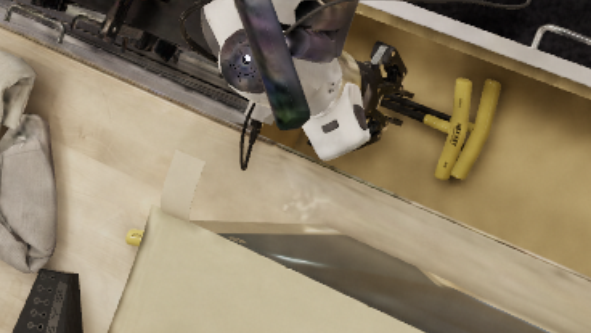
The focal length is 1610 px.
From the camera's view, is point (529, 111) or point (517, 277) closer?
point (517, 277)

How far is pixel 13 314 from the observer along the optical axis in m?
2.125

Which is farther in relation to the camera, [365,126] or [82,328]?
[82,328]

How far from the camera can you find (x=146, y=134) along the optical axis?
6.699 feet

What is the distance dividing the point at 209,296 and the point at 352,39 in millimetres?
600

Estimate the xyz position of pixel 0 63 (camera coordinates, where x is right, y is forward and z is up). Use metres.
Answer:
(-0.384, 2.109, 0.134)

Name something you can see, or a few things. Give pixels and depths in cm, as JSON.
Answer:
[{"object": "grey cloth", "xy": [20, 168], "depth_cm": 209.4}, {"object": "large hex key", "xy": [458, 169], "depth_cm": 198.5}]

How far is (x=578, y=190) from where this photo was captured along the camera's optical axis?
192.8 cm

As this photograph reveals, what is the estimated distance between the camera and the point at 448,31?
6.232 ft

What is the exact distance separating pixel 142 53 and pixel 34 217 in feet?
1.541

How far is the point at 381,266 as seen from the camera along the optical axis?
69.82 inches

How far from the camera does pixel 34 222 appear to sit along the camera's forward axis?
2077 millimetres

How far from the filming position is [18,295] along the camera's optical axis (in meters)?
2.123

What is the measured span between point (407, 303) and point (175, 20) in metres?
0.697

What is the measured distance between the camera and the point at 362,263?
5.757 ft

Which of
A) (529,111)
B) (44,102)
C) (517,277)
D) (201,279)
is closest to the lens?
(201,279)

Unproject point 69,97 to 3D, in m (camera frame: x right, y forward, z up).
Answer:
(-0.294, 2.105, 0.090)

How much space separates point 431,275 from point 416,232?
59 millimetres
